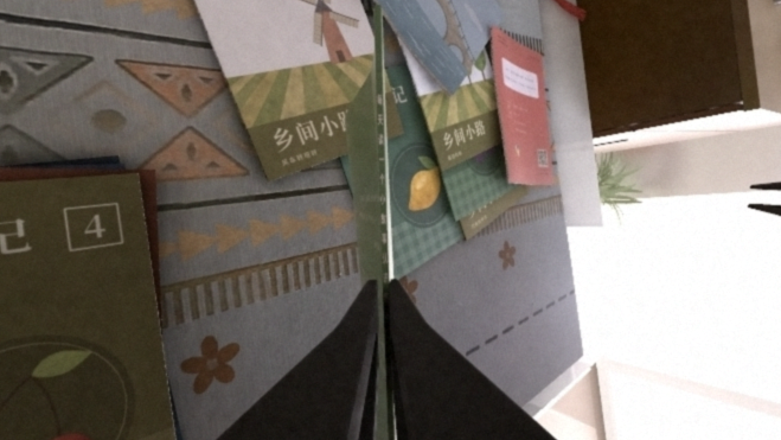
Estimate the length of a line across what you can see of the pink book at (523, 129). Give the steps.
Real size ≈ 22.5 cm
Endpoints: (515, 40), (528, 183)
Apparent size = √((528 − 515)² + (183 − 40)²) = 144 px
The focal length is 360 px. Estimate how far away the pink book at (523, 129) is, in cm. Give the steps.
Distance from the camera = focal length × real size / apparent size = 360 × 22.5 / 144 = 56.2 cm
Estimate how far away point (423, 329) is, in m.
0.077
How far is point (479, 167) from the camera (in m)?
0.489
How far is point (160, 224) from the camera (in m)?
0.270
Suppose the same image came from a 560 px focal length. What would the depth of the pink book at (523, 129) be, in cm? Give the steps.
Distance from the camera = focal length × real size / apparent size = 560 × 22.5 / 144 = 87.5 cm
